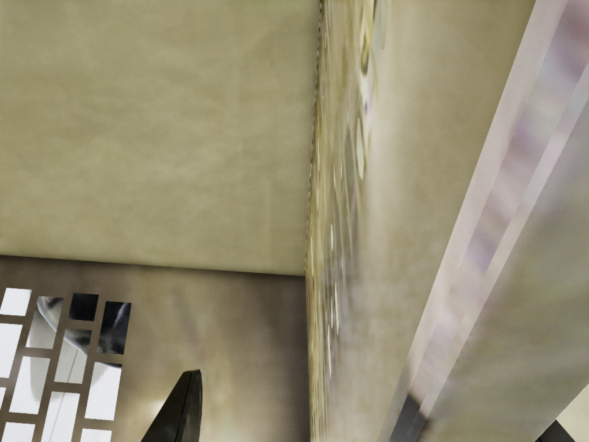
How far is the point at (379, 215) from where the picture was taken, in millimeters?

Close to 95 mm.

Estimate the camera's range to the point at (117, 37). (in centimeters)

21.4 cm.

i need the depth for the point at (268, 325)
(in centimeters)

It's 31.7 cm away.

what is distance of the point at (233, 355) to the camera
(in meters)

0.310 m.

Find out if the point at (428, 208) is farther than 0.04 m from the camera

yes

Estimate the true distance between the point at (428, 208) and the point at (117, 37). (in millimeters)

Looks like 172 mm.

